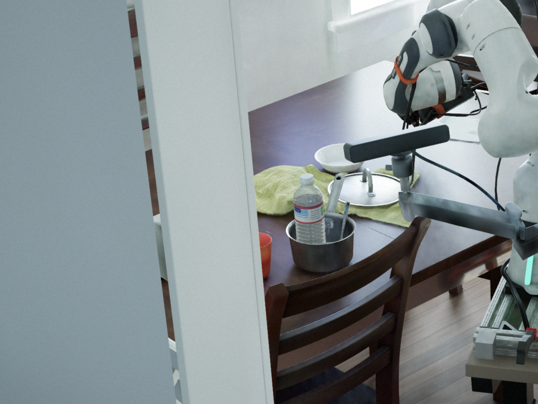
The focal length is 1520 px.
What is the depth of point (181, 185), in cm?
229.1
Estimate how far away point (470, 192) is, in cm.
361.6
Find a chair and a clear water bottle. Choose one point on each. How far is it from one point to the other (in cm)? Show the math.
Chair: at (329, 384), depth ≈ 314.6 cm
Clear water bottle: at (305, 200), depth ≈ 327.7 cm
Difference in the image plane ≈ 38.3 cm
Depth difference = 327.7 − 314.6 = 13.1 cm
Distance = √(difference in the image plane² + depth difference²) = √(38.3² + 13.1²) = 40.5 cm
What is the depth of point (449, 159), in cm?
379.4
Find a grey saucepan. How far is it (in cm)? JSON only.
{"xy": [315, 254], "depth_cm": 327.7}
